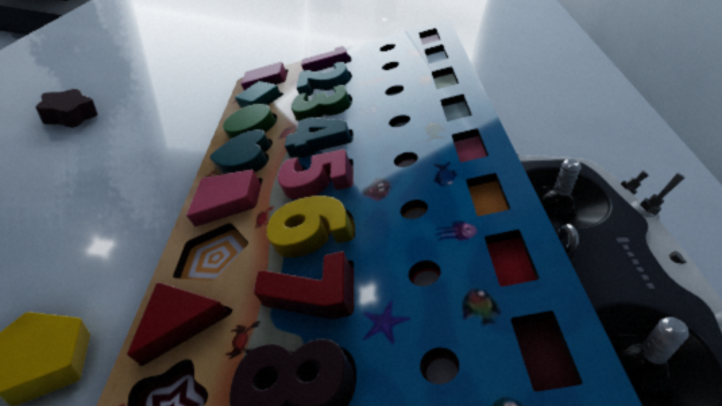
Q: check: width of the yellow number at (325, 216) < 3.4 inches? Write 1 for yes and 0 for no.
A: 1
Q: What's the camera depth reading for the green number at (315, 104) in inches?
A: 10.4
